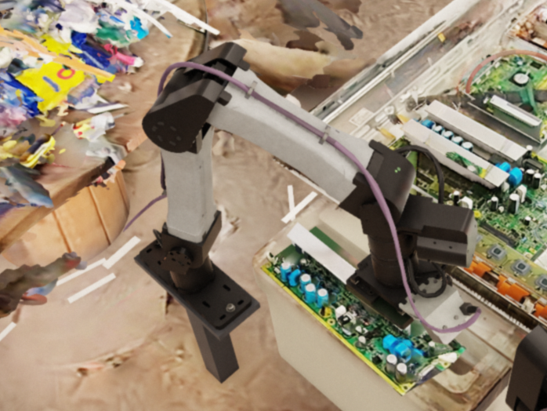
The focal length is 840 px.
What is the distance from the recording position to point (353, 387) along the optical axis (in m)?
1.303

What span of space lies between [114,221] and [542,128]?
0.840m

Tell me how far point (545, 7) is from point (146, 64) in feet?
2.414

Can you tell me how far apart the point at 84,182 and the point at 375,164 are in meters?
0.466

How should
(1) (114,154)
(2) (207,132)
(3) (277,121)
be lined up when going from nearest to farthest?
(3) (277,121) → (2) (207,132) → (1) (114,154)

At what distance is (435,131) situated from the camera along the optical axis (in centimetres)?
133.7

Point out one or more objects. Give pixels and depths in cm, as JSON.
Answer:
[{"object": "white strip", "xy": [117, 254], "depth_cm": 168.9}]

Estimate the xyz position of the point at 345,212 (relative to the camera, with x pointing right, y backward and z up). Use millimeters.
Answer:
(113, -1327, -12)

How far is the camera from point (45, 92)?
1.262 meters

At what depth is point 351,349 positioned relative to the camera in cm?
118.0

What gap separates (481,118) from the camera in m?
1.378

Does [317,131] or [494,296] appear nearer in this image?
[317,131]

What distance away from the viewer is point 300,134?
921mm

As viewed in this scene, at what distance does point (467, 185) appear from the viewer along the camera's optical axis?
1.294m

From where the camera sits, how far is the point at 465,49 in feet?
4.975

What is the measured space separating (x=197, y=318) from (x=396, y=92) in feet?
1.759

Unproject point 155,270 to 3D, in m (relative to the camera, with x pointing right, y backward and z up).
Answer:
(-0.181, -1.297, -0.099)

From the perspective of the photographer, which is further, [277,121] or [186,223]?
[186,223]
